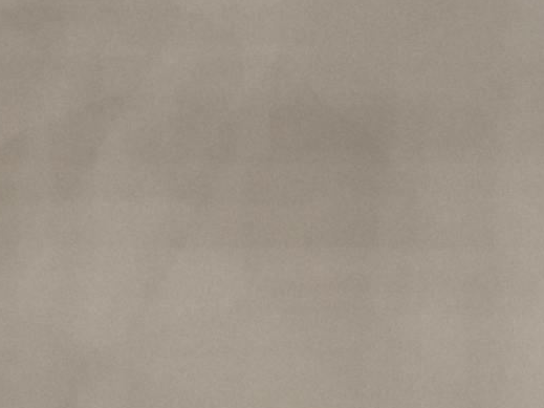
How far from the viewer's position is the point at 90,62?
0.077 meters

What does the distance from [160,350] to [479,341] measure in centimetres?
2.0

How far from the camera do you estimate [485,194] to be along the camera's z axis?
0.080 meters

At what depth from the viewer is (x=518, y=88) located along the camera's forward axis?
79mm

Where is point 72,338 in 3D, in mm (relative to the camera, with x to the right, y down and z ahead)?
(-12, 8, 80)

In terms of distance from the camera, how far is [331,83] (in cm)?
7.8

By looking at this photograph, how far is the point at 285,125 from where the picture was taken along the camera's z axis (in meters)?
0.078

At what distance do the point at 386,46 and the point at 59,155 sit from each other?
21 mm

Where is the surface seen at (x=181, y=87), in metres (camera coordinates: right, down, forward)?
(-0.005, -0.007, 0.078)

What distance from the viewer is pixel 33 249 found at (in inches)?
3.09

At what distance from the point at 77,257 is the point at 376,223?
0.73 inches

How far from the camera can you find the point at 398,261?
80 mm

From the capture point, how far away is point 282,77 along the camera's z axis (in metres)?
0.078

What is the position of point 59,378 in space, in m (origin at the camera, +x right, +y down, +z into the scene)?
(-0.013, 0.011, 0.080)

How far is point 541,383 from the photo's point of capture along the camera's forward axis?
0.269 ft
